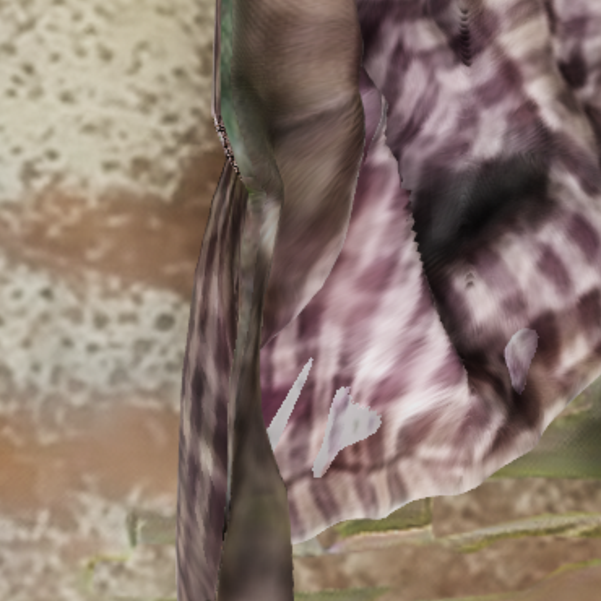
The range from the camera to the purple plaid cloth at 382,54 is 9.5 in.
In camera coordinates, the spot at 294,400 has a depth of 9.7 in.
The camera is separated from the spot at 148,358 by 10.3 in.
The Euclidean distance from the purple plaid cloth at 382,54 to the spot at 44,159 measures 3.1 in.
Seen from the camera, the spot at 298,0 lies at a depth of 7.8 in.
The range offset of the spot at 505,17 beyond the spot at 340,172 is 2.1 in.
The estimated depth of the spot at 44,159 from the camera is 9.9 in.
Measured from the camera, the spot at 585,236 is 10.0 in away.
